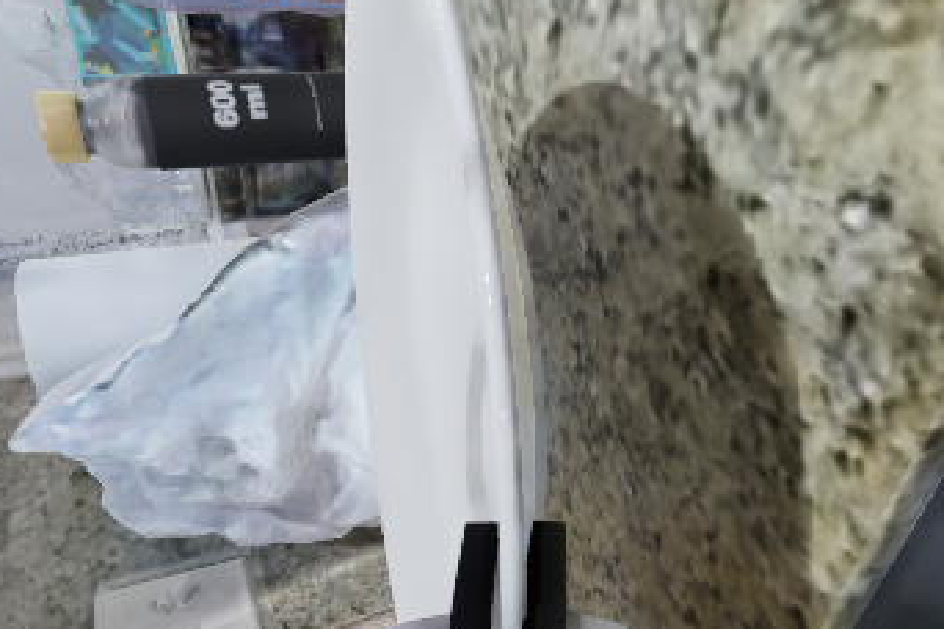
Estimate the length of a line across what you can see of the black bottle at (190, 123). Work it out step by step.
Physical size ≈ 6.6 cm
Edges: (189, 74), (191, 167)
Apparent size = sqrt((191 - 189)^2 + (167 - 74)^2) = 93 px
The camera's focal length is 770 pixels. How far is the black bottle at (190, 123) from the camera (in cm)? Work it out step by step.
Distance = focal length * physical size / apparent size = 770 * 6.6 / 93 = 54.6 cm
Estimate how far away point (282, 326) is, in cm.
51.3
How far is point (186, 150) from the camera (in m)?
0.57
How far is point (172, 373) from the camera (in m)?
0.53
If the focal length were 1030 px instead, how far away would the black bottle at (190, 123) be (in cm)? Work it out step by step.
Distance = focal length * physical size / apparent size = 1030 * 6.6 / 93 = 73.1 cm
